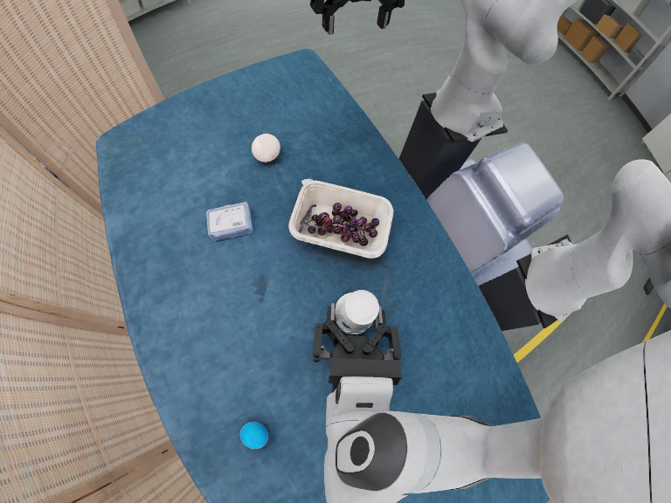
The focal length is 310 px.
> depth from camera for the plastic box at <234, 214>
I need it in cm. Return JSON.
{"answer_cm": 58.2}
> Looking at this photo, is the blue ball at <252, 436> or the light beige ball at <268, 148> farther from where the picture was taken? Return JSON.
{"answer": "light beige ball"}
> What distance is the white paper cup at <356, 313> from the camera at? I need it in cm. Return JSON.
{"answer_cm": 45.6}
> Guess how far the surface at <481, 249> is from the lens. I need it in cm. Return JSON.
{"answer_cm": 74.5}
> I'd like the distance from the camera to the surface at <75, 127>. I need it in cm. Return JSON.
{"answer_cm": 70.3}
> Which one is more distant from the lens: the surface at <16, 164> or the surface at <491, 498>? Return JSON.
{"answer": "surface at <16, 164>"}
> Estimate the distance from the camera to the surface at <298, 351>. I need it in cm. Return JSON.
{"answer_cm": 53.8}
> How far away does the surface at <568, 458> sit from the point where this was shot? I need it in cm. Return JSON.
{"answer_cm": 10.1}
